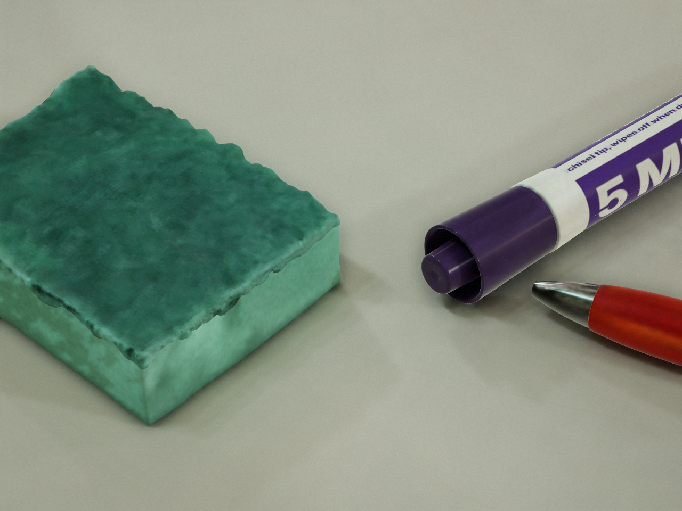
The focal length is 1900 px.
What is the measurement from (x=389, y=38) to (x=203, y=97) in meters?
0.05

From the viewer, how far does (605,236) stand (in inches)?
16.96

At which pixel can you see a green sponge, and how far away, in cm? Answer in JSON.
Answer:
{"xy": [164, 277], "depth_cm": 39.3}

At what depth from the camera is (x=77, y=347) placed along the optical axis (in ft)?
1.29

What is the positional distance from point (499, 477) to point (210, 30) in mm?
171

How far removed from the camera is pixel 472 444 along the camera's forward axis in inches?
15.05

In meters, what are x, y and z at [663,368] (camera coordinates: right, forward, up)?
(0.068, 0.398, -0.024)

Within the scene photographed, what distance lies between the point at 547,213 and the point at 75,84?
0.378ft

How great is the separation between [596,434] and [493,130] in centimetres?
10.3

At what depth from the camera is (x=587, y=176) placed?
421 mm

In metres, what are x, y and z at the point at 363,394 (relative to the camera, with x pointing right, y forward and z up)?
(0.005, 0.393, -0.029)

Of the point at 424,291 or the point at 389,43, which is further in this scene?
the point at 389,43

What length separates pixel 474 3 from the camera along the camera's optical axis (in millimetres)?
504

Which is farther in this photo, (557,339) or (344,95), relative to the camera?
(344,95)

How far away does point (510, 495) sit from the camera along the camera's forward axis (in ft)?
1.22

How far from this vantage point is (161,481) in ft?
1.23

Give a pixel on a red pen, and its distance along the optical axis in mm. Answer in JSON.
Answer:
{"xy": [641, 324], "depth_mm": 393}

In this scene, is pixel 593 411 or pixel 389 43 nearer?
pixel 593 411

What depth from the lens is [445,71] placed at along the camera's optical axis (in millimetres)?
481
